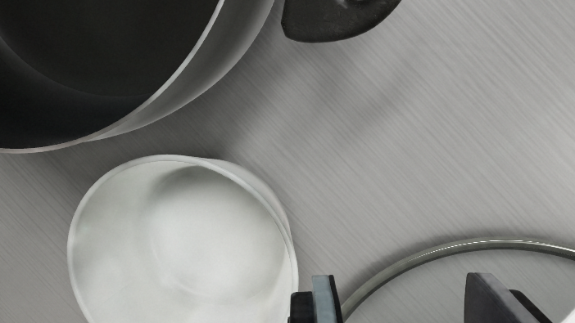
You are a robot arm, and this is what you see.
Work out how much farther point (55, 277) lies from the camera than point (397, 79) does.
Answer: My estimate is 3 in.
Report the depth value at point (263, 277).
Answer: It's roughly 13 in from the lens.
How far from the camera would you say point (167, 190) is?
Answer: Roughly 13 in from the viewpoint.
